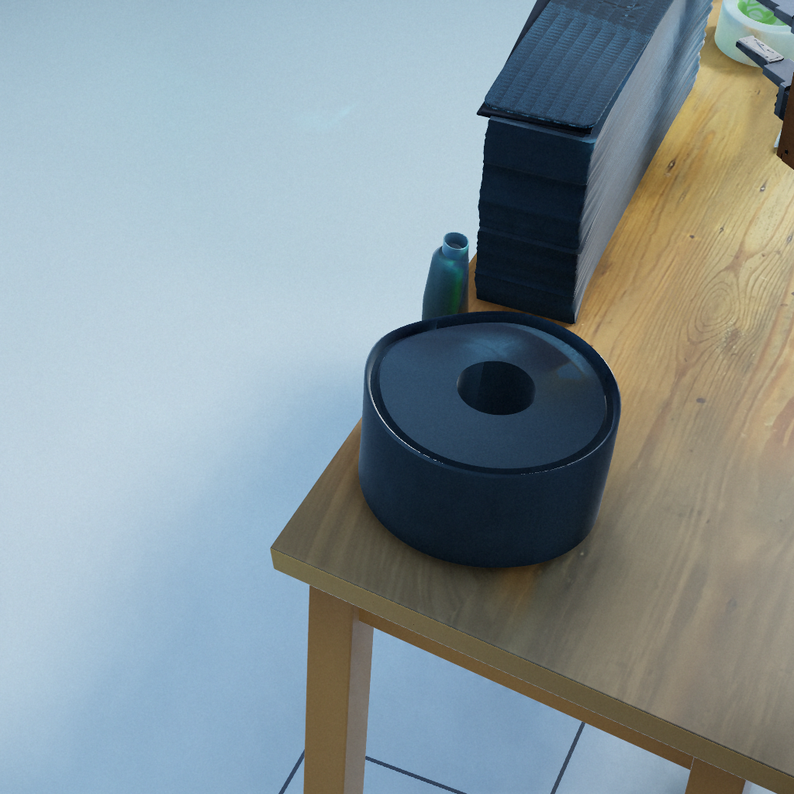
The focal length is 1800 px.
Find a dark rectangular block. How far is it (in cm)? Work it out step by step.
Position in the image: (493, 112)
Endpoints: (482, 108), (591, 131)
Size in the image = √((591 - 482)² + (131 - 108)²) = 111 px
Actual size ≈ 9.1 cm
Depth = focal length · actual size / size in the image = 1800 · 9.1 / 111 = 147.6 cm
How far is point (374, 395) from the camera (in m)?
1.349
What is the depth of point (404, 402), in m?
1.338
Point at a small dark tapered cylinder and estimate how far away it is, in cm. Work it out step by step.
Position in the image: (449, 274)
Endpoints: (428, 276), (469, 276)
Size in the image = 469 - 428 = 41 px
Actual size ≈ 3.5 cm
Depth = focal length · actual size / size in the image = 1800 · 3.5 / 41 = 153.7 cm
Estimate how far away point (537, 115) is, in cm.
145.4
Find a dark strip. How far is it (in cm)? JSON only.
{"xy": [574, 70], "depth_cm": 150.4}
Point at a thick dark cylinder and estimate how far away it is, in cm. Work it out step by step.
Position in the image: (511, 467)
Endpoints: (361, 430), (614, 446)
Size in the image = √((614 - 361)² + (446 - 430)²) = 254 px
Actual size ≈ 18.8 cm
Depth = focal length · actual size / size in the image = 1800 · 18.8 / 254 = 133.2 cm
